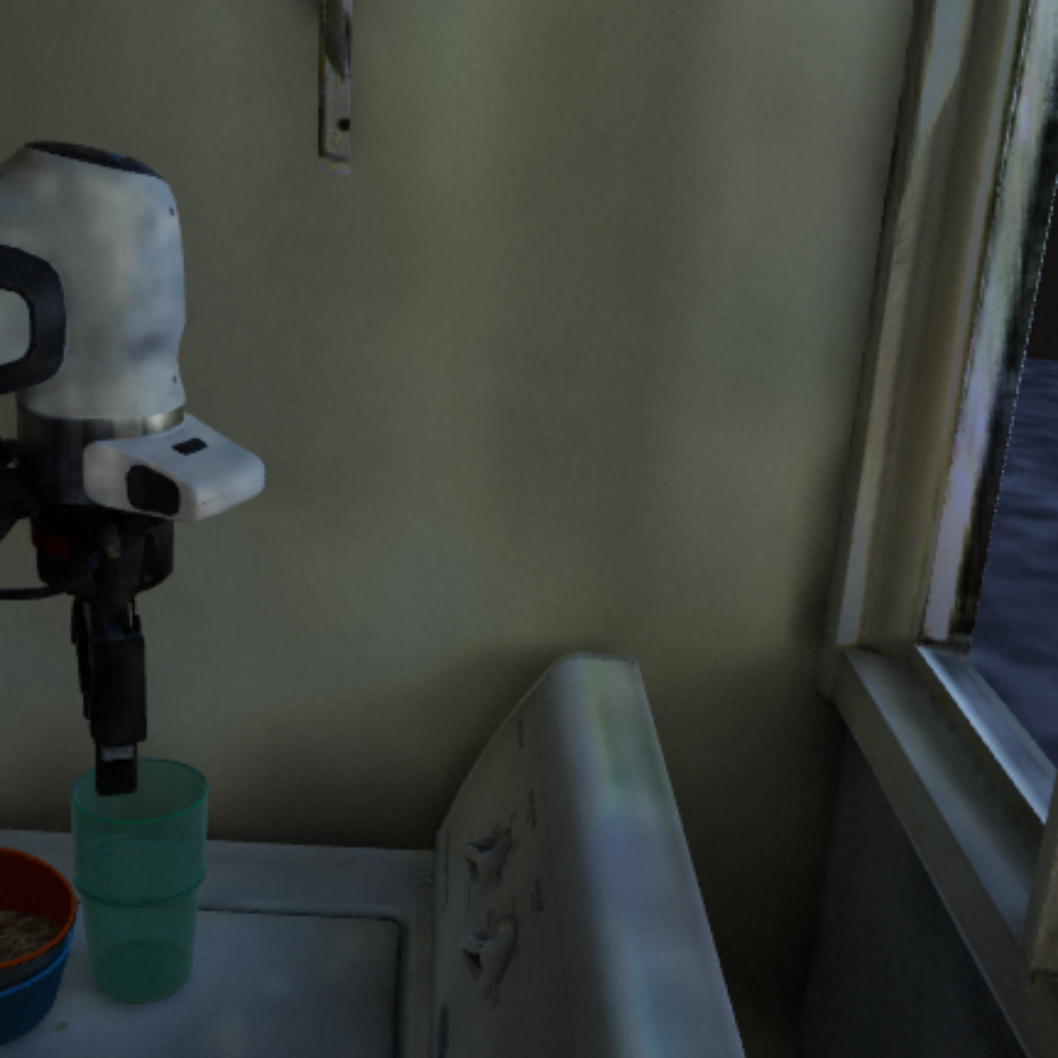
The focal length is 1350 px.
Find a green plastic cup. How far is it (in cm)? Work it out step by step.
Location: (143, 924)
Edges: (73, 880), (203, 880)
Size in the image = 203 - 73 = 130 px
Real size ~ 8.0 cm
Distance = focal length * real size / size in the image = 1350 * 8.0 / 130 = 83.1 cm
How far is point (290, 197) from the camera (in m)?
0.958
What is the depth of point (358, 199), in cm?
95.9
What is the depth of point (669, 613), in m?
1.066
